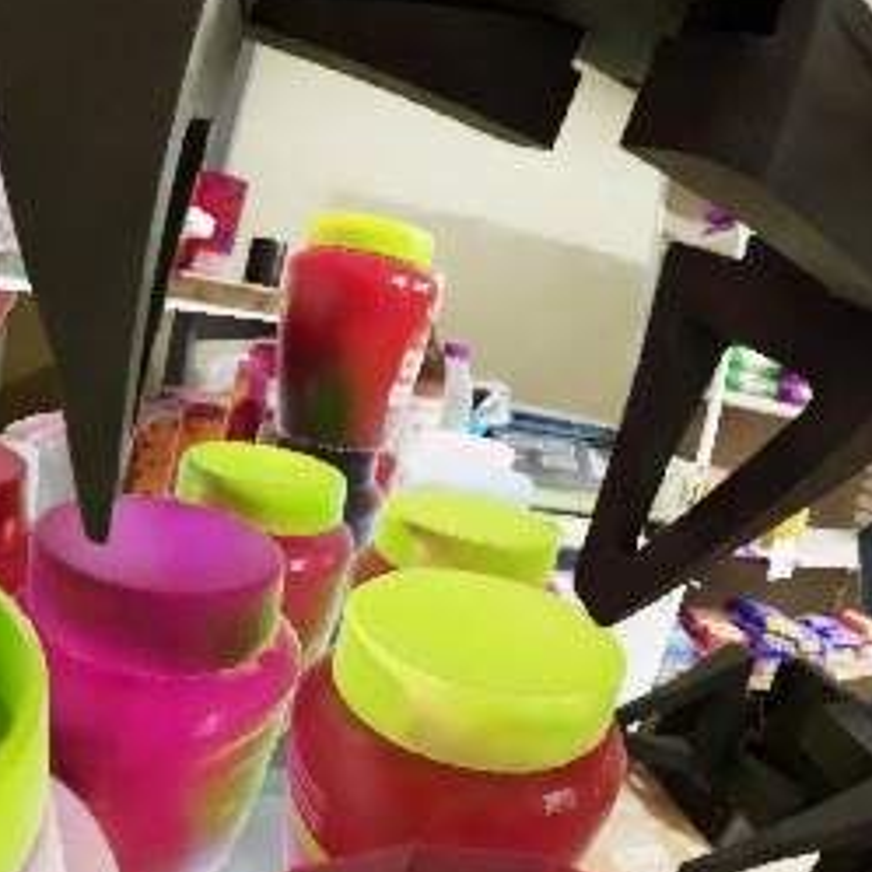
Width across the red jar at (337, 362), please.
That'd be about 9.3 cm.
